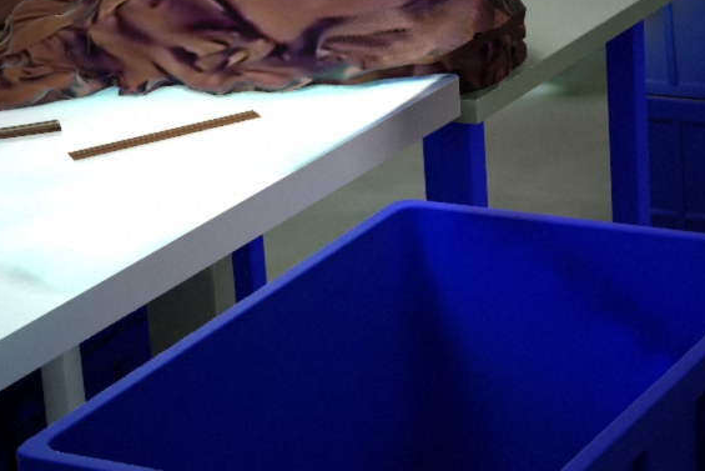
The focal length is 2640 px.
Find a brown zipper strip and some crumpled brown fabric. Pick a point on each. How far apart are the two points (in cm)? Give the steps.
Brown zipper strip: at (92, 151), depth: about 248.1 cm
Crumpled brown fabric: at (225, 70), depth: about 266.2 cm
Difference across the image: about 14.3 cm
Depth difference = 266.2 - 248.1 = 18.1 cm
Total distance = sqrt(difference across the image^2 + depth difference^2) = sqrt(14.3^2 + 18.1^2) = 23.1 cm
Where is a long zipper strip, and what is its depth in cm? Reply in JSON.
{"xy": [41, 126], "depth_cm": 255.9}
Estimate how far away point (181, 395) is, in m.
2.179
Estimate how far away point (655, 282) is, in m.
2.392
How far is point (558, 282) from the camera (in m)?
2.442
